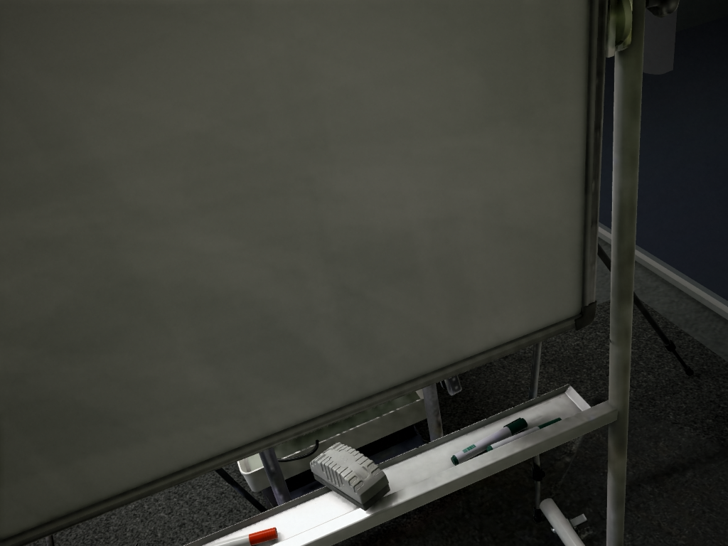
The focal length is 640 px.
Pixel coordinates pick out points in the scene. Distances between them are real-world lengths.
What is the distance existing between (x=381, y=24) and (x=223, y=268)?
30.5cm

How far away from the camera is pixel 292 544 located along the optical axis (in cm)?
94.8

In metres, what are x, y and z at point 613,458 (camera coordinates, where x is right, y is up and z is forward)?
(0.436, -0.325, 1.113)

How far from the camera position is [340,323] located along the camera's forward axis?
79.9 cm

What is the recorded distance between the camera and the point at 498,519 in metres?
1.690

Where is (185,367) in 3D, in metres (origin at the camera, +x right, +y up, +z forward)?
(-0.211, -0.112, 0.754)

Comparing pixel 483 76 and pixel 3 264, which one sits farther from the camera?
pixel 483 76

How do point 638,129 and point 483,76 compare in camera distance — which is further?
point 638,129

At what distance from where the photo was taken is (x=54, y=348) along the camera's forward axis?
684mm

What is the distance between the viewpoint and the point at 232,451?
0.842 m

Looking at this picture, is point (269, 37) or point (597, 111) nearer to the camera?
point (269, 37)

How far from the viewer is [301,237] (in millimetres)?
718

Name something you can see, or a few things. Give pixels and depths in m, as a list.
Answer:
- eraser [352,469]: 0.986 m
- marker [465,454]: 1.039 m

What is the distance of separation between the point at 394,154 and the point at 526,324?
35.5cm

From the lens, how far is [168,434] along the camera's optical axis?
31.31 inches

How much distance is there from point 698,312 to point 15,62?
2.237 metres

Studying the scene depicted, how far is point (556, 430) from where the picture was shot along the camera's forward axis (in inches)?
40.55

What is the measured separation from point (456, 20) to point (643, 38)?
9.32 inches
